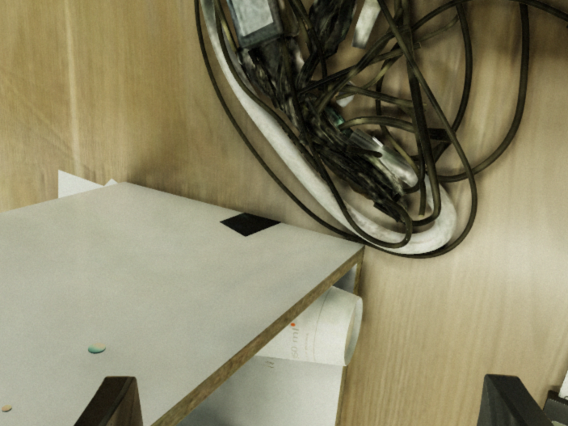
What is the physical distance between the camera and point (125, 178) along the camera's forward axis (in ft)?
1.911

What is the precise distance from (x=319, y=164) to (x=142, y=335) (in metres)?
0.206

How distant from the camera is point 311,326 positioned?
1.330 ft

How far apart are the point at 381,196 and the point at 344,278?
8.8cm

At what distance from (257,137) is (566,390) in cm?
33.7

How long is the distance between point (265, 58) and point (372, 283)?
0.729 feet

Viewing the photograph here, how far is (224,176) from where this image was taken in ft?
1.683

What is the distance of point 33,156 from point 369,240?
1.536ft

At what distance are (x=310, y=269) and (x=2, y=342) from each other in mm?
212

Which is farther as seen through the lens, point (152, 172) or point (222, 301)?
point (152, 172)

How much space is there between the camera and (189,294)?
341 millimetres

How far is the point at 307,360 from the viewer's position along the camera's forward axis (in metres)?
0.423

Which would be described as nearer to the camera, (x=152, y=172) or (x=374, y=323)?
(x=374, y=323)

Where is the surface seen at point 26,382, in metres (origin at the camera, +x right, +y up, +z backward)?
(-0.125, -0.082, -0.246)

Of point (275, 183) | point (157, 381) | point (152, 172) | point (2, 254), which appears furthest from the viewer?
point (152, 172)

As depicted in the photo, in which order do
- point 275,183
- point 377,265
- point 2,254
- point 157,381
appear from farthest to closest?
point 275,183
point 377,265
point 2,254
point 157,381

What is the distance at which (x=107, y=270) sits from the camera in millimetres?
366

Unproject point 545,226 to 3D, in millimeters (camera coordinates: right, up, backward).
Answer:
(197, -10, -377)

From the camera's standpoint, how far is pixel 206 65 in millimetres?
478

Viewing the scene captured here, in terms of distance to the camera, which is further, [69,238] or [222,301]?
[69,238]

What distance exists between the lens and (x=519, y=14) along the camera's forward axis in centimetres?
35.2

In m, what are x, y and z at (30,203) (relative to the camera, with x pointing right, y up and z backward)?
(-0.341, 0.013, -0.682)

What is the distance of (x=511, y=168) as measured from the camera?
0.379m
